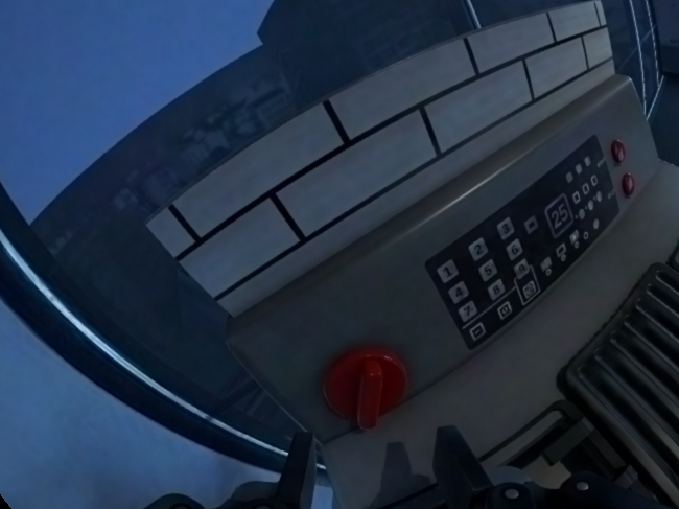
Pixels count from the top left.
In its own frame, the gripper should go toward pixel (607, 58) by 20.4 centimetres to the right and 23.0 centimetres up.
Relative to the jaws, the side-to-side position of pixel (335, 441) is 1.8 centimetres to the left.
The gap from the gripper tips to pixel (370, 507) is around 6.1 centimetres.
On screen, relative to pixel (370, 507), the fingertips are higher.
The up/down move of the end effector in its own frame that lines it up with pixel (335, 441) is 3.8 centimetres down.
